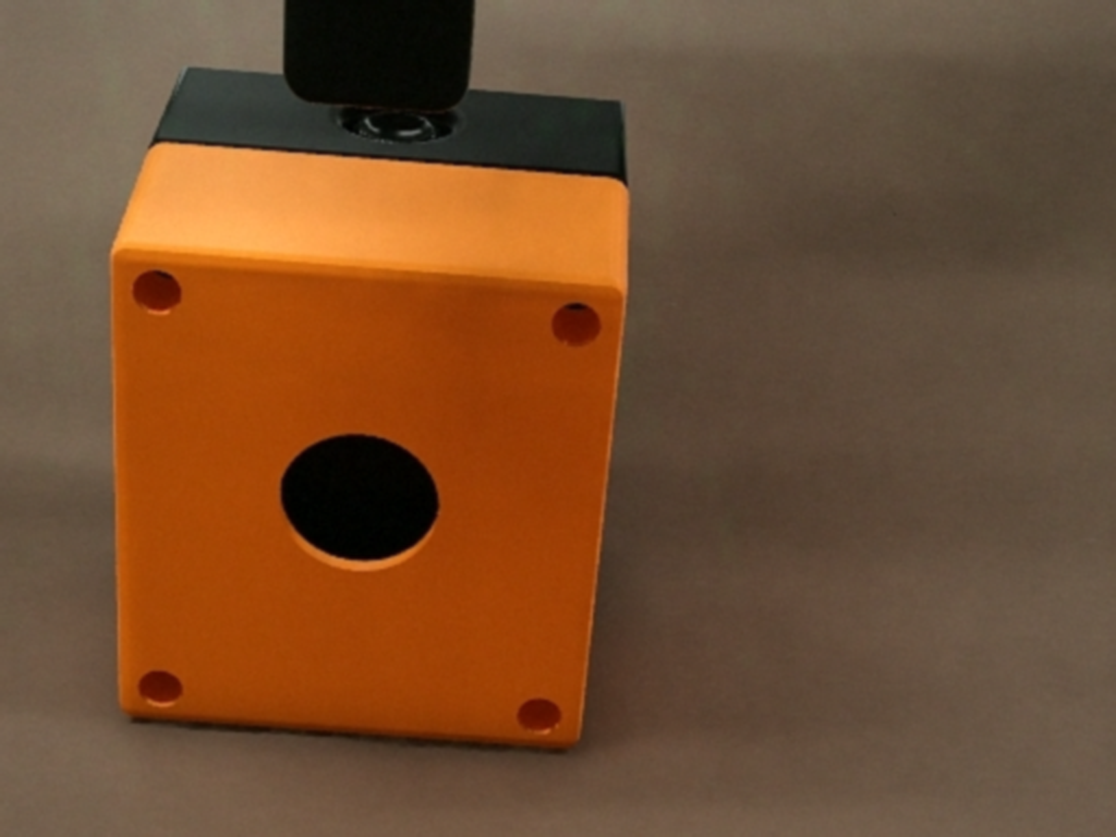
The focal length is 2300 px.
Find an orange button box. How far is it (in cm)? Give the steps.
Position in the image: (328, 308)
Endpoints: (113, 387), (612, 427)
Size in pixels = sqrt((612 - 113)**2 + (427 - 387)**2) = 501 px
Physical size ~ 6.8 cm
Distance = focal length * physical size / size in pixels = 2300 * 6.8 / 501 = 31.2 cm
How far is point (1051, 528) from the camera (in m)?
0.408
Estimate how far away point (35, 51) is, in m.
0.563
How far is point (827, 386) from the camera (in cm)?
44.6
